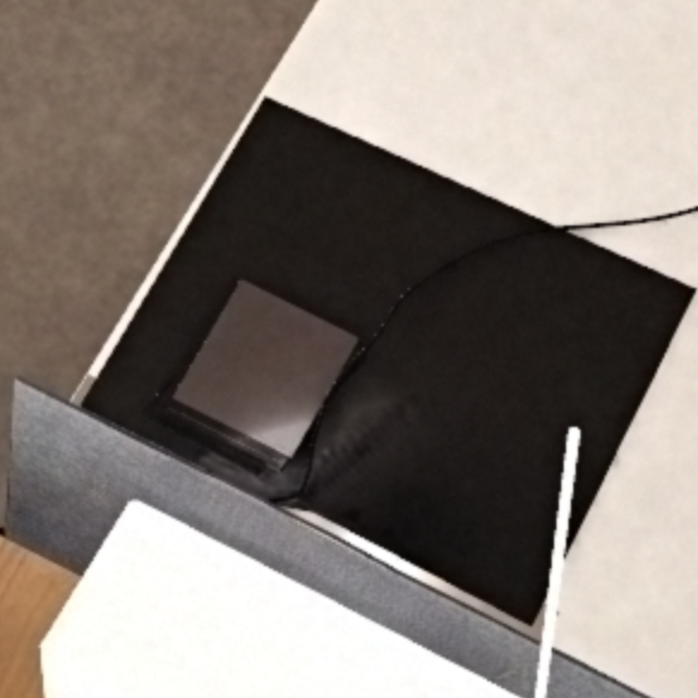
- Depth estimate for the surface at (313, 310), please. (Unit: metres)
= 4.51
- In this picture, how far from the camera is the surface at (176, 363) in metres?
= 4.49
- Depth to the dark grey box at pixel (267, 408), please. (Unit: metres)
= 4.46
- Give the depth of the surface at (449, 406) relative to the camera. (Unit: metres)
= 4.48
